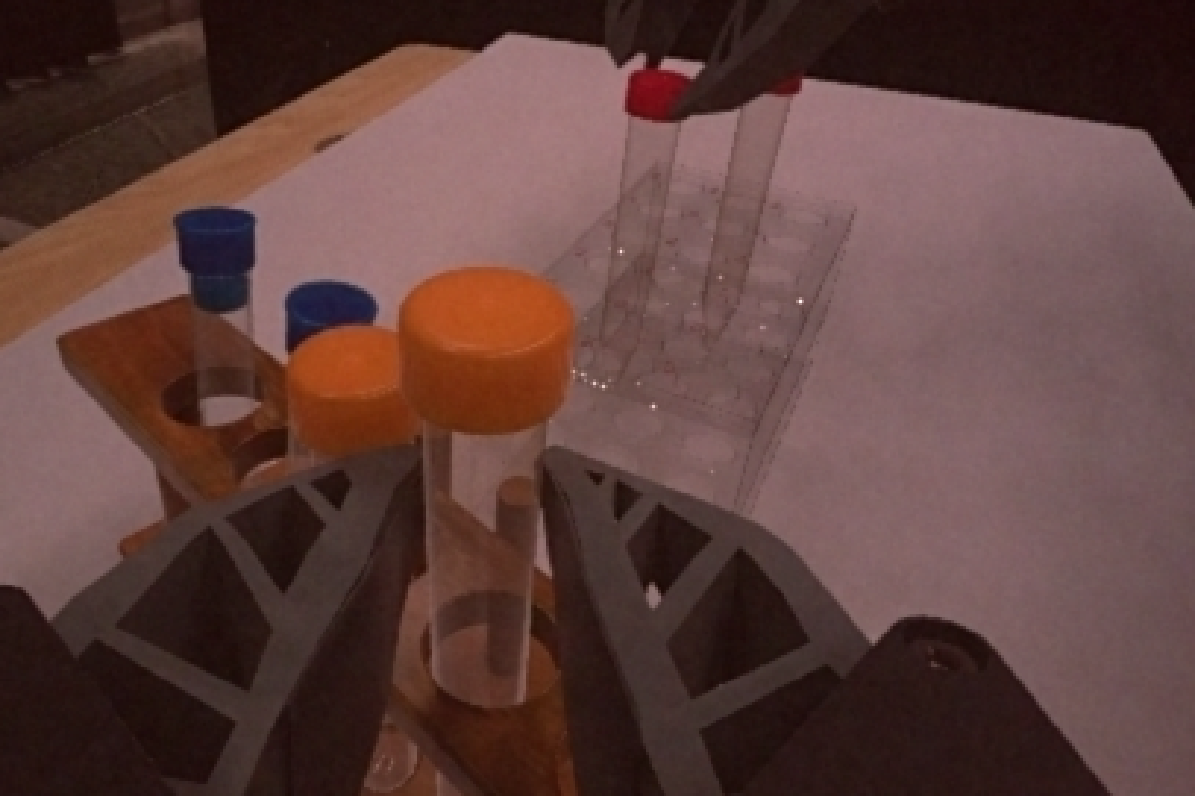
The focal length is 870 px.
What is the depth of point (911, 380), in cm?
36.1
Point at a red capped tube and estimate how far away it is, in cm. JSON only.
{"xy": [750, 180], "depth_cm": 31.6}
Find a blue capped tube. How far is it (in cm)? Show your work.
Position in the image: (215, 336)
Opposite edges: (194, 349), (255, 347)
Size in the image = sqrt((255 - 194)^2 + (349 - 347)^2) = 61 px
Physical size: about 1.3 cm
Depth = focal length * physical size / size in the image = 870 * 1.3 / 61 = 18.5 cm
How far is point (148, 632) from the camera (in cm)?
7.7
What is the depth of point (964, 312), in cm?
40.7
